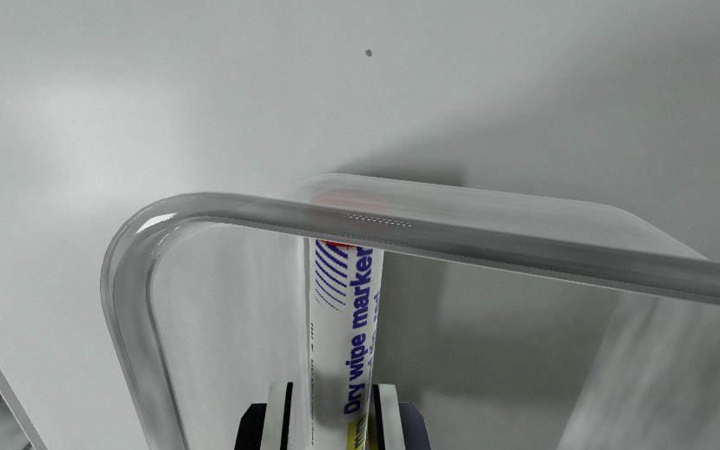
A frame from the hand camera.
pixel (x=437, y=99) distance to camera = 3.4 in
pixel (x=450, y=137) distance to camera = 3.5 in
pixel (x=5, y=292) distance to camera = 6.7 in
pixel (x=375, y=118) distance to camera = 3.6 in
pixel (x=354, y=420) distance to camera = 4.5 in
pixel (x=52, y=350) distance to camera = 7.1 in
